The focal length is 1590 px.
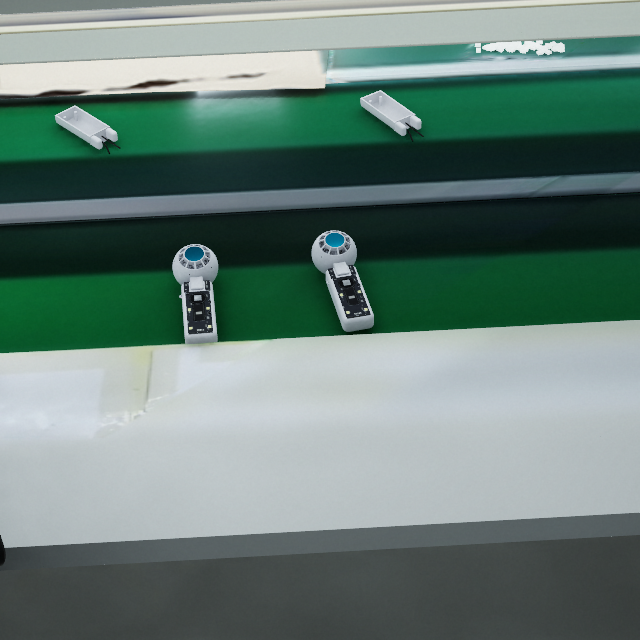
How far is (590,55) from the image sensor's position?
2750 millimetres

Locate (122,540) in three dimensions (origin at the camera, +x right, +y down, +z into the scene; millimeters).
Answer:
(-237, 264, 1910)

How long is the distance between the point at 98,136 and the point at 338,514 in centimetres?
92.7

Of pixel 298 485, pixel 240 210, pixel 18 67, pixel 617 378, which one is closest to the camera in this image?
pixel 298 485

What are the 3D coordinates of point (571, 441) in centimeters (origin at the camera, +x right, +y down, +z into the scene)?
(31.9, 15.4, 202.2)

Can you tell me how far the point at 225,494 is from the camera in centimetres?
196.5

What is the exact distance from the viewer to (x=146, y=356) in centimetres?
216.8

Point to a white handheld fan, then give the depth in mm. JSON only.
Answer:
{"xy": [339, 265], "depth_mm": 2269}

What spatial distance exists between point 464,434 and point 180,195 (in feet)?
2.24

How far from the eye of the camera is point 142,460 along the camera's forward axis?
201.4cm

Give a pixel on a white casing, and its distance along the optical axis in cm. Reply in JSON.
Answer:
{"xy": [401, 119], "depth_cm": 259.2}

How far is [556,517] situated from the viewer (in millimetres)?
1923

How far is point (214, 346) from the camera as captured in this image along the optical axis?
2.18 meters

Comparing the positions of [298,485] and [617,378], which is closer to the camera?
[298,485]

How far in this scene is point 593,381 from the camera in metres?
2.11

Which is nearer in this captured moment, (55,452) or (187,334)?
(55,452)

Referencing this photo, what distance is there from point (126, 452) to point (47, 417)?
129mm

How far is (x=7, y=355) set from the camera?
217.6 cm

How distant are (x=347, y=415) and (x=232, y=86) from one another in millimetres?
831
